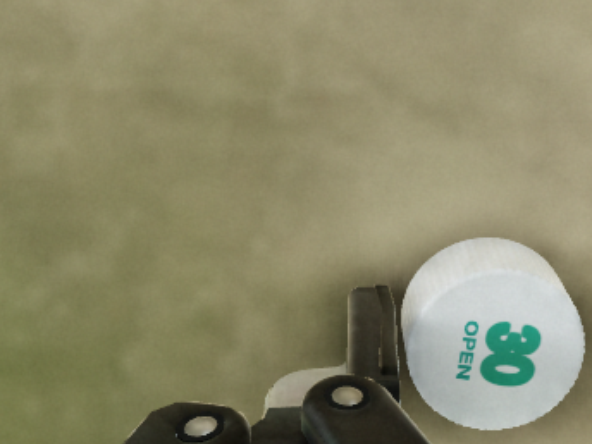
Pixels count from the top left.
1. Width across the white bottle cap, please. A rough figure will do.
roughly 3 cm
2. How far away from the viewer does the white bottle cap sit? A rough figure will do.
roughly 15 cm
